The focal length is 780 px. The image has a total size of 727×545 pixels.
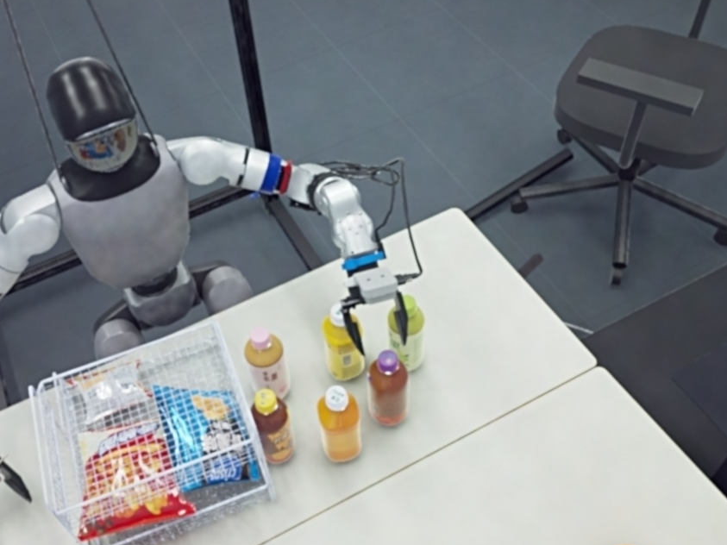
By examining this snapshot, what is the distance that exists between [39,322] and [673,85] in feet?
6.046

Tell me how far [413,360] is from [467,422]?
0.127m

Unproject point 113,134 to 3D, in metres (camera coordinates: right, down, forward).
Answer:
(-0.349, -0.193, 1.049)

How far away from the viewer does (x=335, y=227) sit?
1.120 metres

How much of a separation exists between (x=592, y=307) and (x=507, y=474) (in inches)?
46.52

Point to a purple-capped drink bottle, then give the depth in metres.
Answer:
(393, 388), 1.156 metres

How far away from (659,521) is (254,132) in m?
1.446

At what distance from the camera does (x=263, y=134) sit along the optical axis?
2194 millimetres

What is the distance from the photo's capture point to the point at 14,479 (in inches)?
44.92

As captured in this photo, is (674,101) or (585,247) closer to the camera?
(674,101)

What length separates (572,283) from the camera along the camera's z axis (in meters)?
2.339

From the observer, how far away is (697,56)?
2201 mm

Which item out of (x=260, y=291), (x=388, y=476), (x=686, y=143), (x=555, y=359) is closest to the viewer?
(x=388, y=476)

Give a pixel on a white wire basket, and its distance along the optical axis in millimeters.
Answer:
(241,400), 1044 millimeters

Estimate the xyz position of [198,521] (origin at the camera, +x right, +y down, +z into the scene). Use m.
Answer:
(-0.238, 0.356, 1.128)

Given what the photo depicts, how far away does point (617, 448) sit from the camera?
4.031 ft

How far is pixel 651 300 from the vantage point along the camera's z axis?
229.7 centimetres

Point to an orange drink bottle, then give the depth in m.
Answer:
[347,444], 1.169 m

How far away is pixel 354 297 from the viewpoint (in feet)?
3.669

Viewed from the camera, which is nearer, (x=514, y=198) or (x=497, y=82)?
(x=514, y=198)
